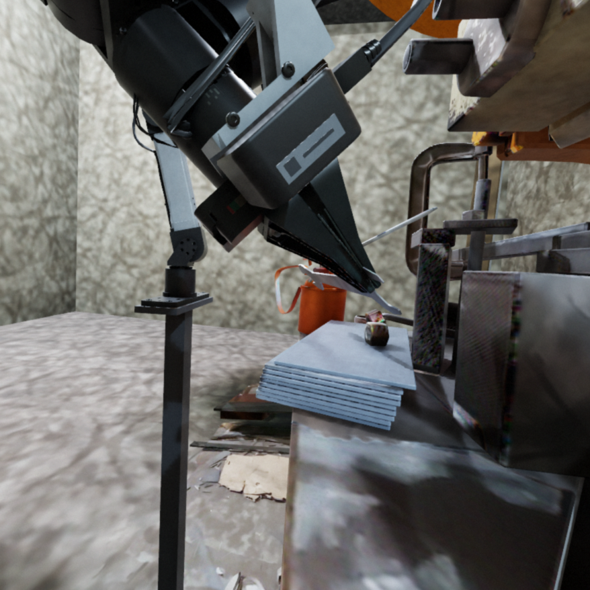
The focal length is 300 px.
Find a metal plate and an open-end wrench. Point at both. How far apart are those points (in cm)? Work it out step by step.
Metal plate: pixel (331, 399), depth ≈ 19.9 cm
Open-end wrench: pixel (326, 279), depth ≈ 27.5 cm
Gap in the image plane ≈ 8.1 cm
Depth gap = 27.5 − 19.9 = 7.6 cm
Straight-line distance = √(gap in the image plane² + depth gap²) = √(8.1² + 7.6²) = 11.1 cm
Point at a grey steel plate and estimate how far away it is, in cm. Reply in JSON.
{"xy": [347, 346], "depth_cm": 26.6}
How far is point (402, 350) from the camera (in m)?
0.261
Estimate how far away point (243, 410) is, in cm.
148.9
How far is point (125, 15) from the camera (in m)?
0.168
